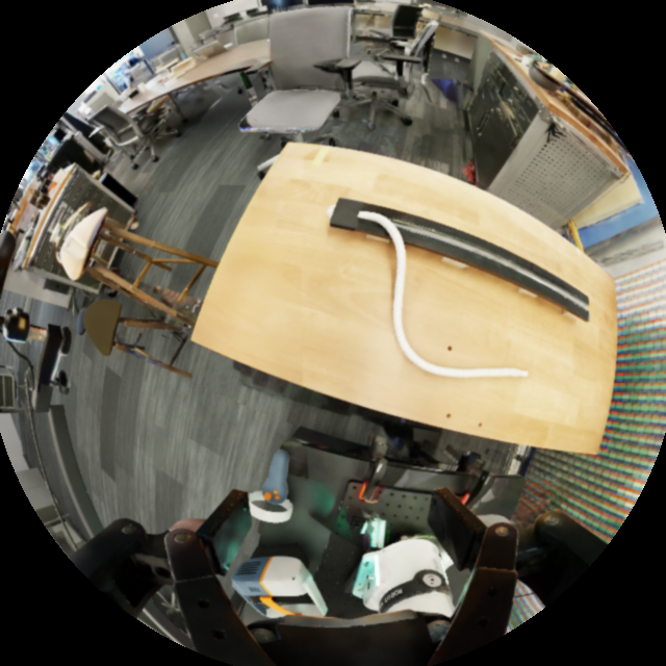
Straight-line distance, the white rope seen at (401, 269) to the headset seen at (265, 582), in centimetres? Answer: 63.3 cm
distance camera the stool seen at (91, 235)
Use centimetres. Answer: 57.2 cm
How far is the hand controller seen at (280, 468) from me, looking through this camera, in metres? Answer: 0.385 m
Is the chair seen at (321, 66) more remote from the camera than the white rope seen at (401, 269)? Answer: yes
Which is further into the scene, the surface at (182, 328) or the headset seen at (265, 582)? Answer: the surface at (182, 328)
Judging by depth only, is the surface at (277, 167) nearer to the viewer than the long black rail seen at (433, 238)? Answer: no
